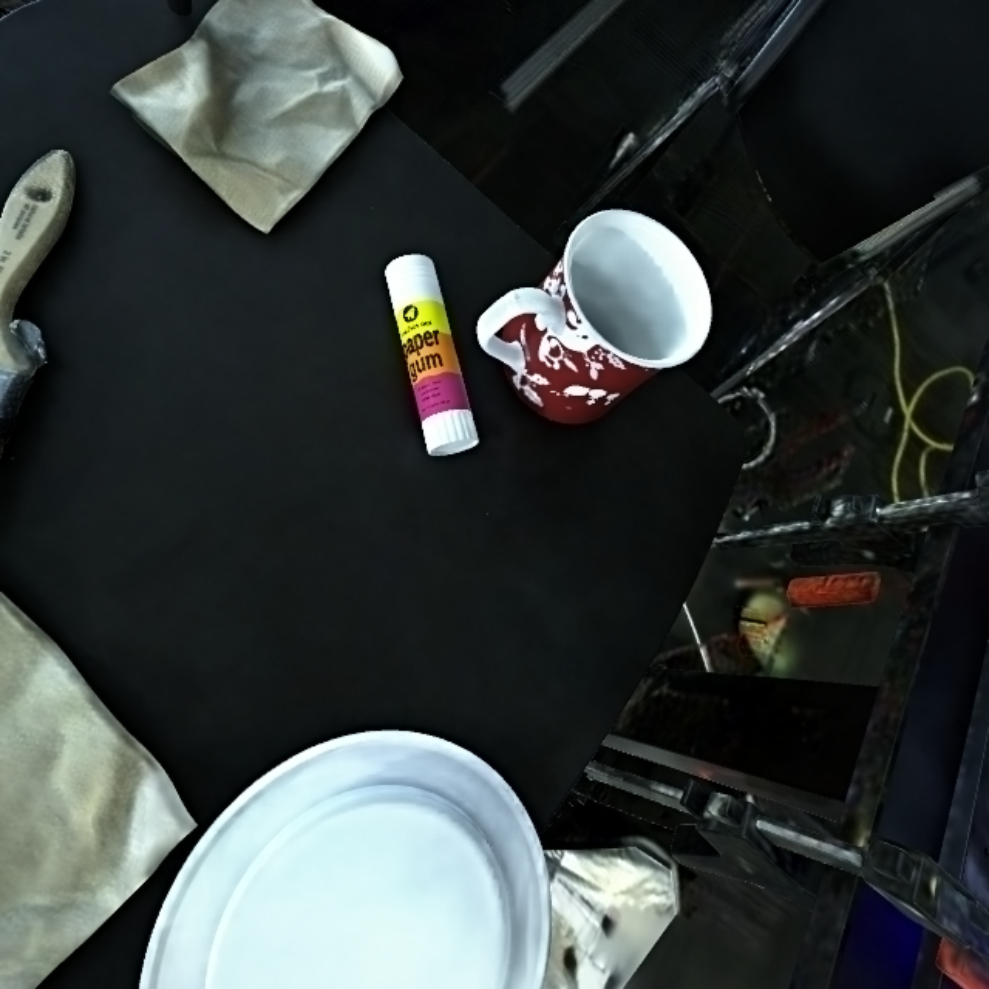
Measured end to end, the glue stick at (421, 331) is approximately 3.5 inches.
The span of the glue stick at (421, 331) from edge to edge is 1.1 inches.
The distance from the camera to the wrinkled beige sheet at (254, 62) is 14.1 inches.
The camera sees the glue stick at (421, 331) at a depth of 13.0 inches.
